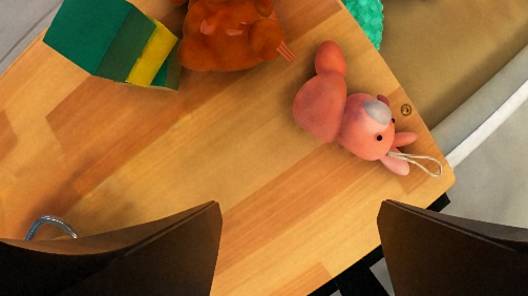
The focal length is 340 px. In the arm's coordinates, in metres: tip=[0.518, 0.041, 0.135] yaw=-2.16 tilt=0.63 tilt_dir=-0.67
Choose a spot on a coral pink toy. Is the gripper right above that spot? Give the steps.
Coral pink toy: at (330, 110)
Where the gripper would land: (285, 172)
Offset right in the image ≈ 0.019 m
Offset up in the image ≈ 0.035 m
Image right, in the arm's axes = (cos(yaw), sin(yaw)) = (cos(-2.16), sin(-2.16)) = (-0.556, -0.831)
Image up, in the arm's axes = (-sin(yaw), cos(yaw)) = (0.831, -0.556)
Move = offset right · image right + offset up · image up = 0.019 · (-0.556, -0.831) + 0.035 · (0.831, -0.556) = (0.019, -0.035) m
Goal = tip + move = (0.518, 0.041) + (0.019, -0.035) = (0.537, 0.006) m
Length of the move = √(0.019² + (-0.035)²) = 0.040 m
Lined up (within 0.02 m)? 0.040 ≥ 0.02, so no
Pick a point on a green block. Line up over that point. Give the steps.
Green block: at (103, 29)
Where the gripper would land: (285, 172)
Offset right in the image ≈ -0.070 m
Offset up in the image ≈ 0.063 m
Image right, in the arm's axes = (cos(yaw), sin(yaw)) = (cos(-2.16), sin(-2.16)) = (-0.556, -0.831)
Image up, in the arm's axes = (-sin(yaw), cos(yaw)) = (0.831, -0.556)
Move = offset right · image right + offset up · image up = -0.070 · (-0.556, -0.831) + 0.063 · (0.831, -0.556) = (0.091, 0.023) m
Goal = tip + move = (0.518, 0.041) + (0.091, 0.023) = (0.609, 0.064) m
Length of the move = √(0.091² + 0.023²) = 0.094 m
Already lined up (within 0.02 m)? 0.094 ≥ 0.02, so no
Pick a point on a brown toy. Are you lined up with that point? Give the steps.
Brown toy: at (229, 4)
Where the gripper would land: (285, 172)
Offset right in the image ≈ -0.030 m
Offset up in the image ≈ 0.088 m
Image right, in the arm's axes = (cos(yaw), sin(yaw)) = (cos(-2.16), sin(-2.16)) = (-0.556, -0.831)
Image up, in the arm's axes = (-sin(yaw), cos(yaw)) = (0.831, -0.556)
Move = offset right · image right + offset up · image up = -0.030 · (-0.556, -0.831) + 0.088 · (0.831, -0.556) = (0.090, -0.024) m
Goal = tip + move = (0.518, 0.041) + (0.090, -0.024) = (0.608, 0.017) m
Length of the move = √(0.090² + (-0.024)²) = 0.093 m
Lined up (within 0.02 m)? 0.093 ≥ 0.02, so no
